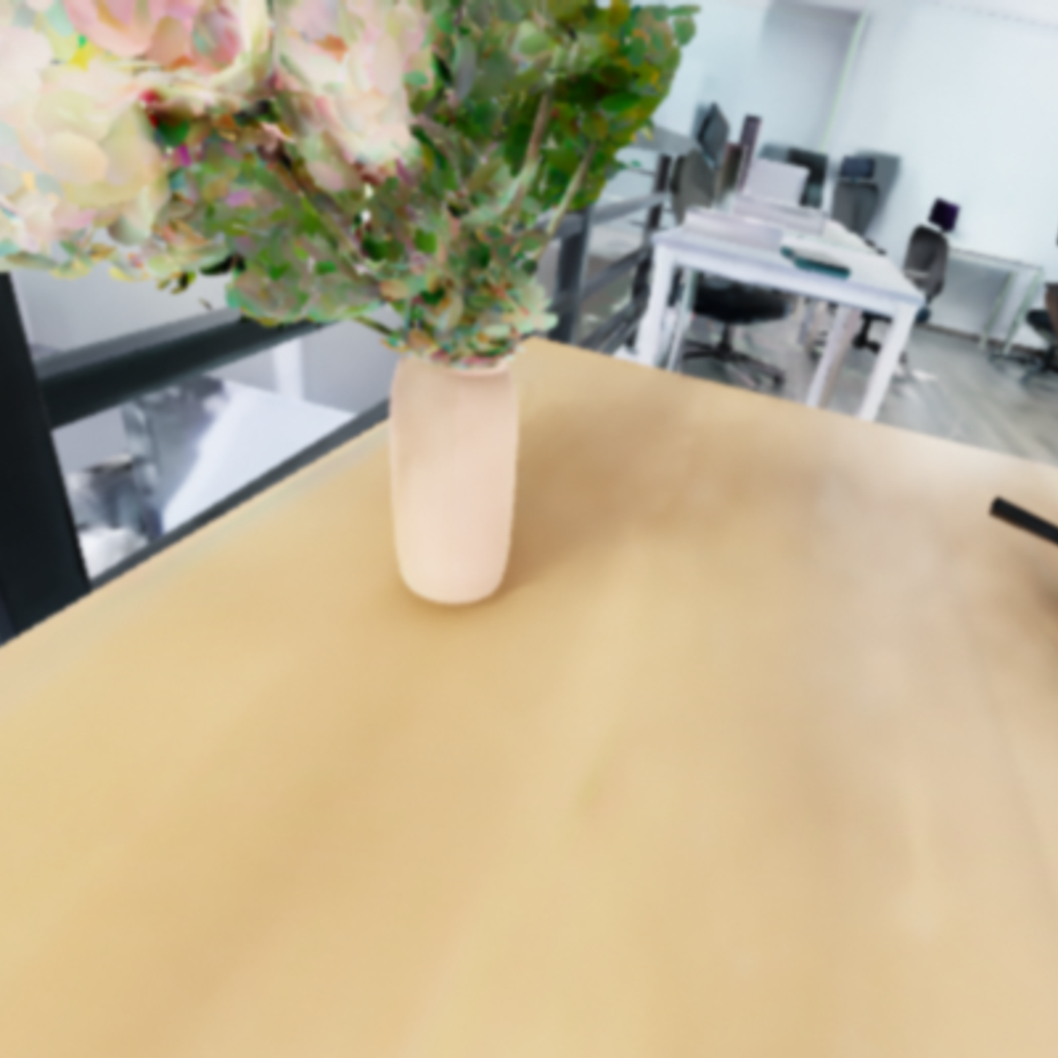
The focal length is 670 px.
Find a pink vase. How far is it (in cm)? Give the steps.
Position in the image: (450, 448)
Edges: (391, 477), (515, 477)
Size in pixels = 515 − 391 = 124 px
Physical size ≈ 5.6 cm
Distance from the camera = focal length × physical size / size in pixels = 670 × 5.6 / 124 = 30.3 cm
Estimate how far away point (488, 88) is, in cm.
17.3
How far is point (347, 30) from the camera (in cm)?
16.1
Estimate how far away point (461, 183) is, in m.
0.18
